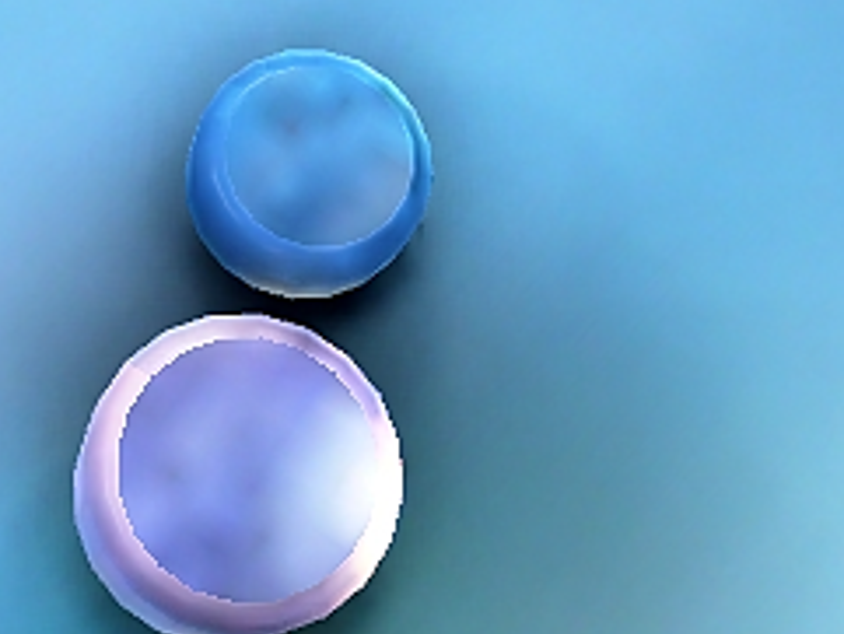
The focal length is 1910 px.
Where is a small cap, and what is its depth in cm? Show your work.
Pixel: (180, 506)
Opposite edges: (74, 479), (402, 479)
Size in pixels = 402 − 74 = 328 px
Physical size ≈ 3.2 cm
Depth = focal length × physical size ÷ size in pixels = 1910 × 3.2 ÷ 328 = 18.6 cm
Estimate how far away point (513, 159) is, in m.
0.22
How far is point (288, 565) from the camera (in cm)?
17.9
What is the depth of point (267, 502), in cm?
18.1
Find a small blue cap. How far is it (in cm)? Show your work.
Pixel: (337, 180)
Opposite edges: (238, 276), (374, 73)
Size in pixels = √((374 − 238)² + (276 − 73)²) = 244 px
Physical size ≈ 2.6 cm
Depth = focal length × physical size ÷ size in pixels = 1910 × 2.6 ÷ 244 = 20.4 cm
